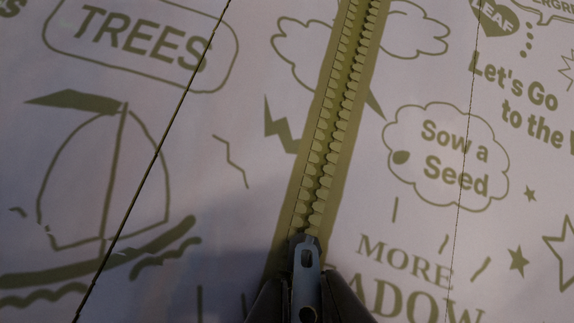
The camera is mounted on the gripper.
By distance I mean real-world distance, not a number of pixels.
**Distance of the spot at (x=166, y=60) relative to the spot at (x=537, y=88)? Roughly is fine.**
approximately 14cm

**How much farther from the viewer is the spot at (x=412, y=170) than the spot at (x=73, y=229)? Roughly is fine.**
approximately 3cm

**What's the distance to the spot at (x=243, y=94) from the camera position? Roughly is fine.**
approximately 9cm

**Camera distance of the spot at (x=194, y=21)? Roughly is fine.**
approximately 9cm

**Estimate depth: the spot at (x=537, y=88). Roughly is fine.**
approximately 13cm

